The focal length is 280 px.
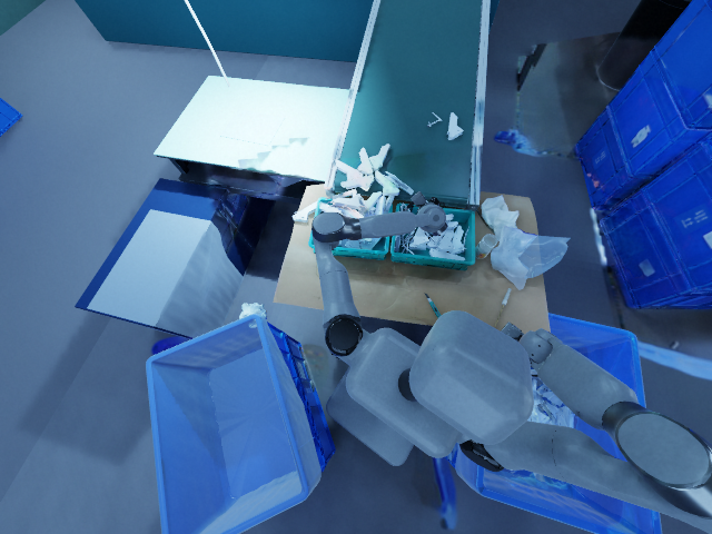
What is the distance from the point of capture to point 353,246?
1225 millimetres

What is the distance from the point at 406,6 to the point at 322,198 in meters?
1.389

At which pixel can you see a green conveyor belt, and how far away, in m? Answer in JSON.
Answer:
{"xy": [428, 49], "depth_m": 1.532}

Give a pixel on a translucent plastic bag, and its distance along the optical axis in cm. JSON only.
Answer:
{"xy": [533, 261], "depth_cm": 113.6}

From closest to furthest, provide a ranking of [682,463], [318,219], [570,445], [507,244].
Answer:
[682,463]
[570,445]
[318,219]
[507,244]

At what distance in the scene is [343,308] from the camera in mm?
755

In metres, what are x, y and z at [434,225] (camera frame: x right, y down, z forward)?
(0.256, -0.136, 0.905)

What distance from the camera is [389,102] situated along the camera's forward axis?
4.652 ft

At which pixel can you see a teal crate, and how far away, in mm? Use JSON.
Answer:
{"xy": [377, 254], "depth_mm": 1174}

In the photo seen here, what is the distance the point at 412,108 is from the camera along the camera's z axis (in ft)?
4.581

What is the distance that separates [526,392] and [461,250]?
0.925m

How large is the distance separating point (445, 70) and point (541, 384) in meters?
1.660

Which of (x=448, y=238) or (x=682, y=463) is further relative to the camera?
(x=448, y=238)

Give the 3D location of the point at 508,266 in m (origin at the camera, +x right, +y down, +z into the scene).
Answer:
(0.624, -0.002, 1.134)

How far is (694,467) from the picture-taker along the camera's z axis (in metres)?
0.326

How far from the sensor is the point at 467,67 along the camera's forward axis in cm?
146.8

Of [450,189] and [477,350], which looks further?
[450,189]

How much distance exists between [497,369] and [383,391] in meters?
0.354

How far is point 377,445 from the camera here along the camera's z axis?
4.550ft

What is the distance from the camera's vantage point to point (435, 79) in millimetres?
1453
